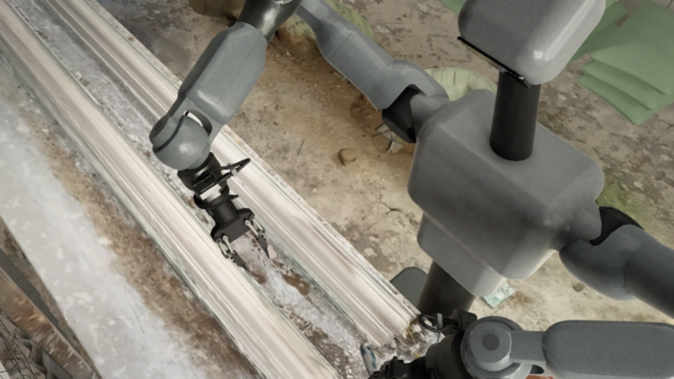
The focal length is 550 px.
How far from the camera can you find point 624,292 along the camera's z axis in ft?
2.718

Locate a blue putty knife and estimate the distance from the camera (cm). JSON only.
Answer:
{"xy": [370, 366], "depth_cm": 97.4}

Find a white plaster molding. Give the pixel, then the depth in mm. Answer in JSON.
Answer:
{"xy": [260, 321], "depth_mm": 1246}

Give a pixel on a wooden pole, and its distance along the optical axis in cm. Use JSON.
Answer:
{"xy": [13, 309], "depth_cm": 91.2}

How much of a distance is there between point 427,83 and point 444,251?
356 mm

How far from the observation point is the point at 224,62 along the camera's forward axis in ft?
3.181

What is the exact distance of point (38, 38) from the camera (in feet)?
6.059

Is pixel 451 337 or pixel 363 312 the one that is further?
pixel 363 312

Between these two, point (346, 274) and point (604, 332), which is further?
point (346, 274)

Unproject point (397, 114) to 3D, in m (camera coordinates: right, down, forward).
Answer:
(0.115, -0.142, 1.048)

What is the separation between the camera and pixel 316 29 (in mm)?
1068

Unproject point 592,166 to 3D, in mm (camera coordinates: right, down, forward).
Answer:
(432, -39, 930)

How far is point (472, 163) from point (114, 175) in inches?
39.80

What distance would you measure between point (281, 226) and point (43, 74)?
95.0 cm

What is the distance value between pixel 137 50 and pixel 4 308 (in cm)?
115.8

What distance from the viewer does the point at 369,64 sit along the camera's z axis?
104.2cm

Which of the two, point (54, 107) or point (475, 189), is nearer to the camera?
point (475, 189)

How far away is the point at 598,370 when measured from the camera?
64.6 cm

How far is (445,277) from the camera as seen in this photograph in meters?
1.252

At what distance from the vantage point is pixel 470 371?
0.734 metres
